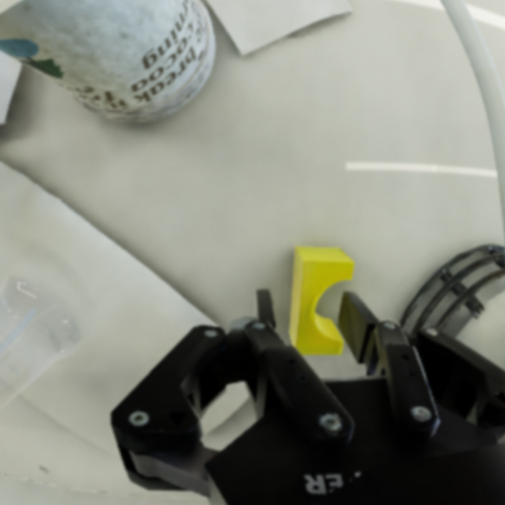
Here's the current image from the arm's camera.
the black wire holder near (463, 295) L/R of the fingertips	right
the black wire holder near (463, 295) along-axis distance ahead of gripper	0.3 in
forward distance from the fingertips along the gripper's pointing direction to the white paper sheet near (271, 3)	1.6 in
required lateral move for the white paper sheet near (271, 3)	left
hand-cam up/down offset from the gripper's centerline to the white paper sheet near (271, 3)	up 7.1 in
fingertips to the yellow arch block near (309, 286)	0.6 in
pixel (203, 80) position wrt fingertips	left 2.2 in, then up 5.0 in, then forward 1.6 in
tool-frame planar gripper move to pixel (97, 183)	left 5.0 in, then up 2.7 in
